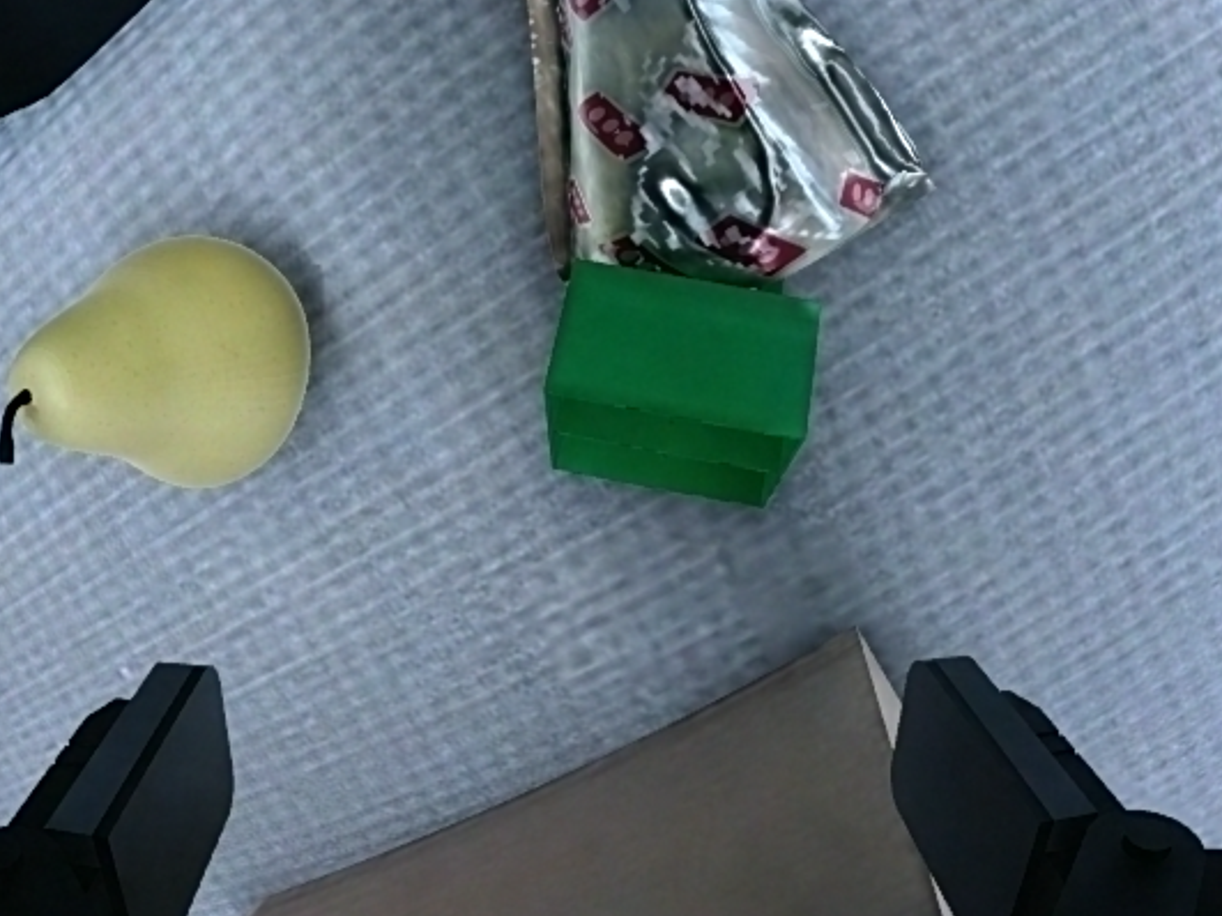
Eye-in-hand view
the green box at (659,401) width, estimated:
6.3cm
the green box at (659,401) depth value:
23.6cm
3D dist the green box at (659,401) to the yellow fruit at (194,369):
11.9cm
